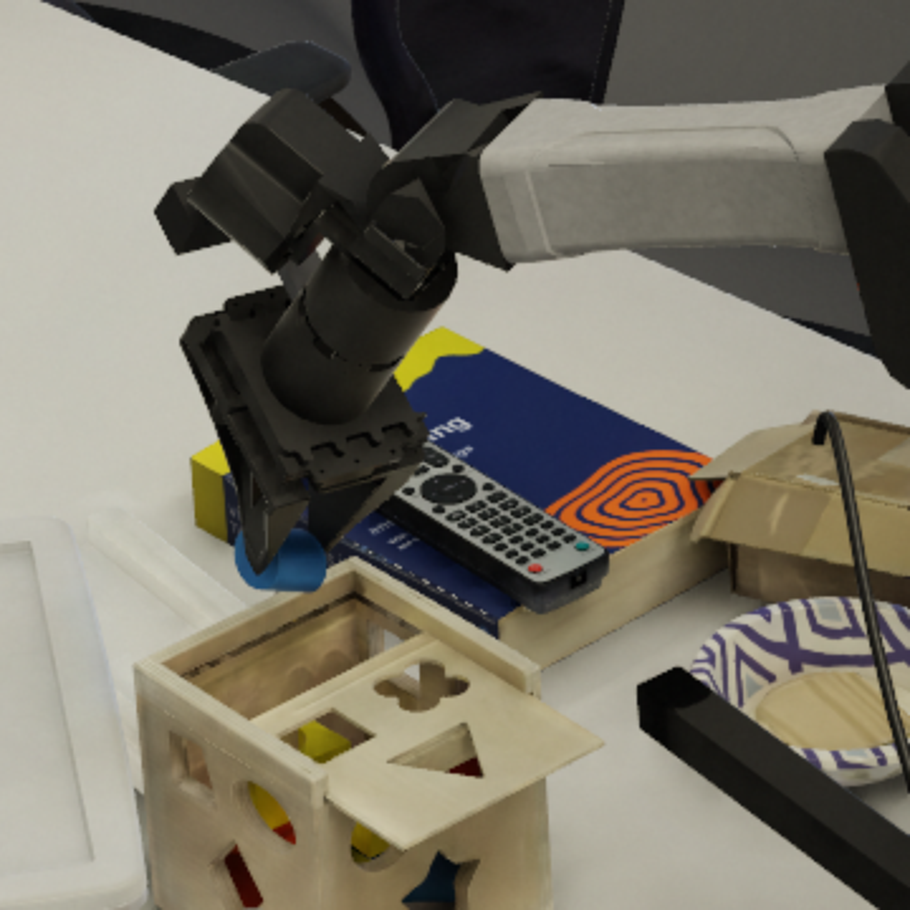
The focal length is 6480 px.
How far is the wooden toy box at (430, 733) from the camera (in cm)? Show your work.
Real size: about 22.4 cm
Endpoints: (139, 733), (594, 733)
Size in the image = 594 - 139 = 455 px
Distance from the camera = focal length * real size / size in the image = 6480 * 22.4 / 455 = 319.0 cm
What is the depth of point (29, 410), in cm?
359.2
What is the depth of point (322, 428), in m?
3.000
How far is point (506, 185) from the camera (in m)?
2.843
